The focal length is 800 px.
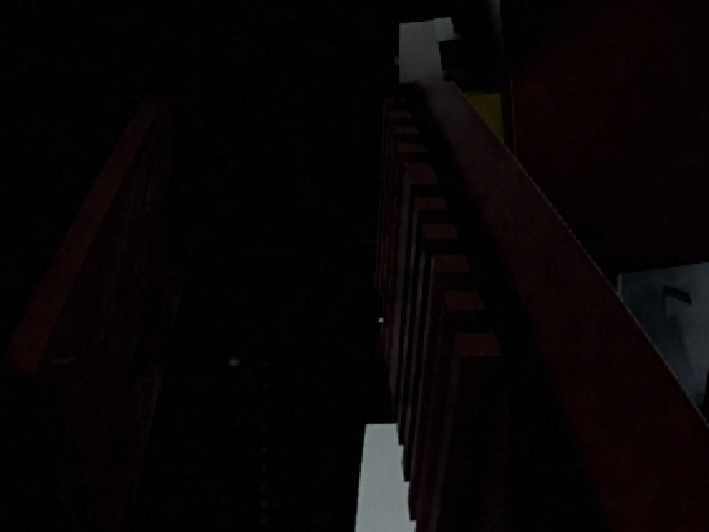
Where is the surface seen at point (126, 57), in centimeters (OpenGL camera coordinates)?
(-2.1, 1.9, -7.0)

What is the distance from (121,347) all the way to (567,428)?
3.1 cm

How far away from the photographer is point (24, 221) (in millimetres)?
46

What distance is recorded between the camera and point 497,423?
0.04 metres

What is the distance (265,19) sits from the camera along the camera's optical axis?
70 mm

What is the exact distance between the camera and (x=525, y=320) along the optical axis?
0.125 ft

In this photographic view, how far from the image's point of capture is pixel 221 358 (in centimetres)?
8.7

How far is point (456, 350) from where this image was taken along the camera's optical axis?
0.04 m

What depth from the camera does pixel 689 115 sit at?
0.10 meters

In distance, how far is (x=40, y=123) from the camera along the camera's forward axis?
0.239ft

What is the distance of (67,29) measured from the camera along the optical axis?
0.225 feet

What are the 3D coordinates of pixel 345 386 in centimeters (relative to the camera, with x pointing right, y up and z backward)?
(-0.1, -1.3, -8.9)

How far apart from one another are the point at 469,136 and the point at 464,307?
0.074 ft

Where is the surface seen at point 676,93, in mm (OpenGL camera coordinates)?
(42, 23, -98)
